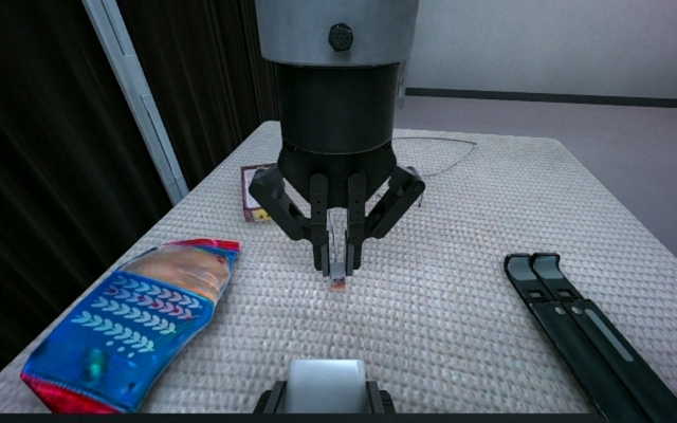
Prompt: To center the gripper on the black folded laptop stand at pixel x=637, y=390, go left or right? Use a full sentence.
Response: The side of the gripper that the black folded laptop stand at pixel x=637, y=390 is on is the right.

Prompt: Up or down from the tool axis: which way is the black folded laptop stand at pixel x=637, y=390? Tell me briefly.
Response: You'd move down.

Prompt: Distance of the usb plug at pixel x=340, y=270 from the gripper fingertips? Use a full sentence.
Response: From the end effector fingertips to the usb plug at pixel x=340, y=270 it is 10.4 cm.

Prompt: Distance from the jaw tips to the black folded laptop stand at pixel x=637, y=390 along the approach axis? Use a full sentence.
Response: Projected onto the approach axis, the distance from the fingertips to the black folded laptop stand at pixel x=637, y=390 comes to 4.1 cm.

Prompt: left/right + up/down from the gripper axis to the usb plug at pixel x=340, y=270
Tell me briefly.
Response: Move the gripper 0.9 cm right and 6.7 cm up.

